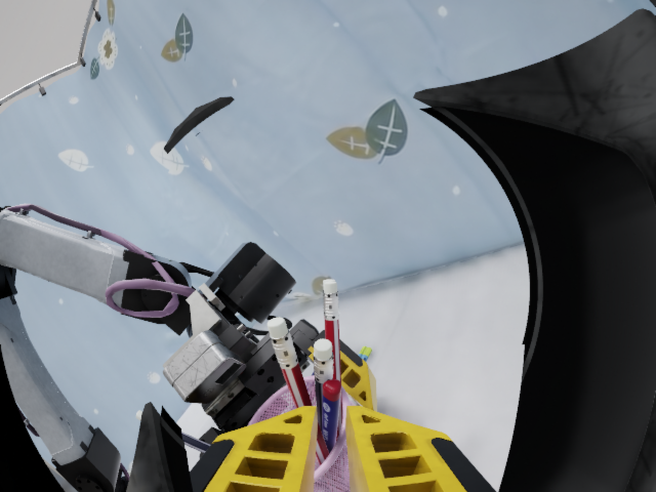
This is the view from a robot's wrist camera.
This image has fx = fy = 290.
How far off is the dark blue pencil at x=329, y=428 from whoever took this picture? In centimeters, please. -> 11.0
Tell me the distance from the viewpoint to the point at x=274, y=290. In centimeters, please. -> 28.1
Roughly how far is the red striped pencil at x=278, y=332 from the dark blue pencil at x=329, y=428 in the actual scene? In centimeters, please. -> 5.6
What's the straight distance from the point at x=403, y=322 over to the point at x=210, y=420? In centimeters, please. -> 34.5
